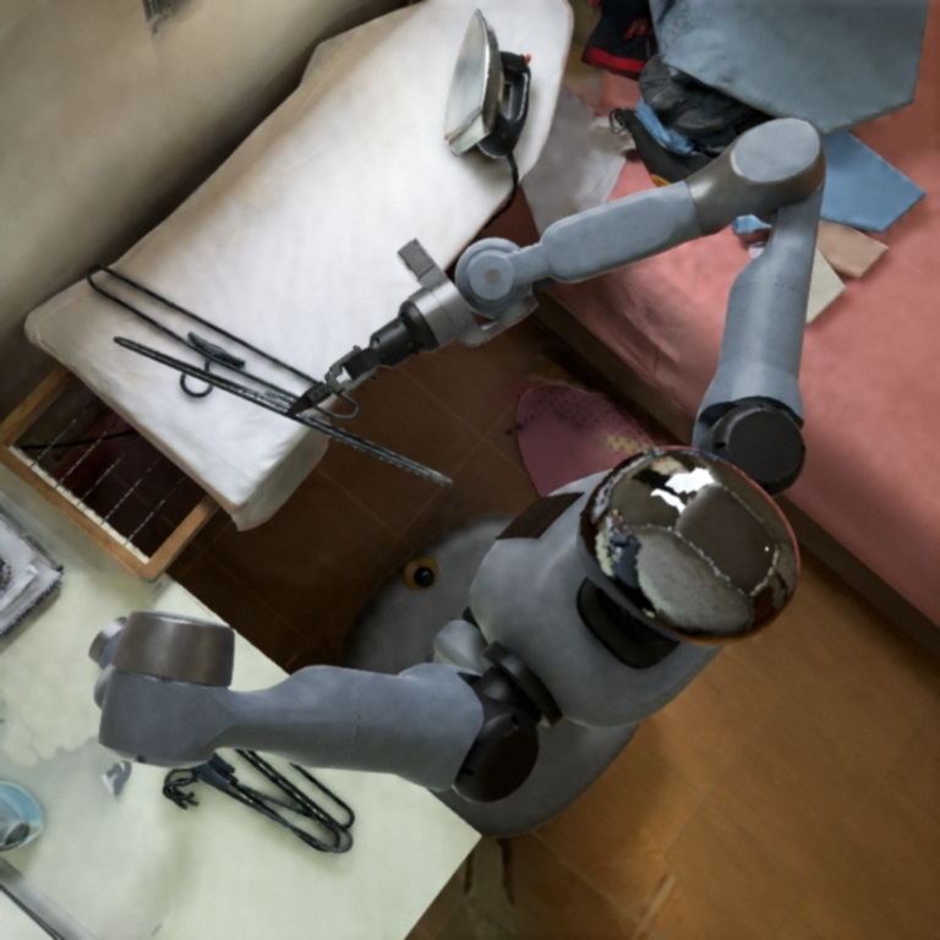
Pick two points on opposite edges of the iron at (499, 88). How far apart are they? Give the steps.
Physical size: about 12.1 cm
Edge pixels: (451, 79), (528, 94)
Apparent size = sqrt((528 - 451)^2 + (94 - 79)^2) = 78 px
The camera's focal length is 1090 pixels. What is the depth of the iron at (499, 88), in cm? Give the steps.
Distance from the camera = focal length * physical size / apparent size = 1090 * 12.1 / 78 = 169.1 cm
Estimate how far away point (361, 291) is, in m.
1.61
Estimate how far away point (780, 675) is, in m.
2.43
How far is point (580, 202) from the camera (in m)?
1.96
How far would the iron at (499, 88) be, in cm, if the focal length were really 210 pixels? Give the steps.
Distance from the camera = focal length * physical size / apparent size = 210 * 12.1 / 78 = 32.6 cm
